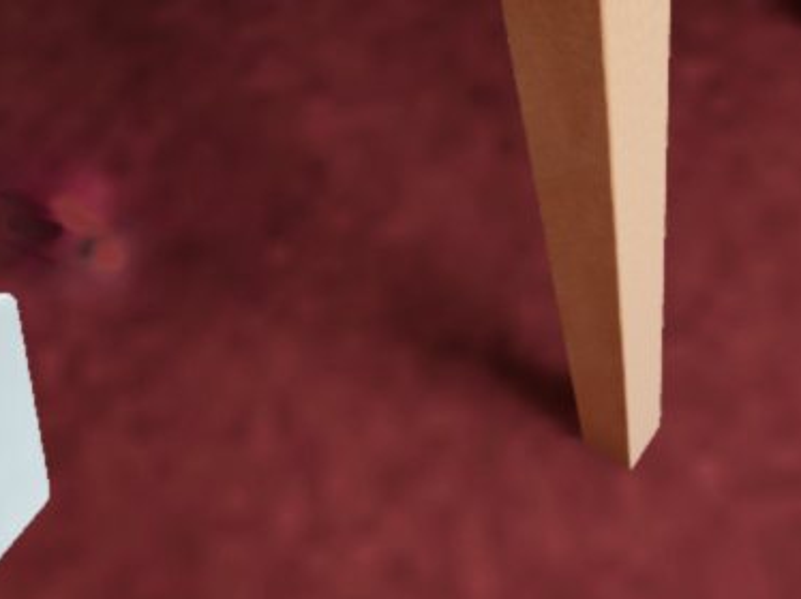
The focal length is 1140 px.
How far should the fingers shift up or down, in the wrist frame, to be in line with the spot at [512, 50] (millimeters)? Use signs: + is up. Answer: 7
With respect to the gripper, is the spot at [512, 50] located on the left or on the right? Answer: right
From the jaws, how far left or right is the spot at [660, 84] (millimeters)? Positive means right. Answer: 72
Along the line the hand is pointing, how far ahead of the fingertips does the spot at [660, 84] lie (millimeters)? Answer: 378
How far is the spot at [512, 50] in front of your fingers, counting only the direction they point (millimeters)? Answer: 348
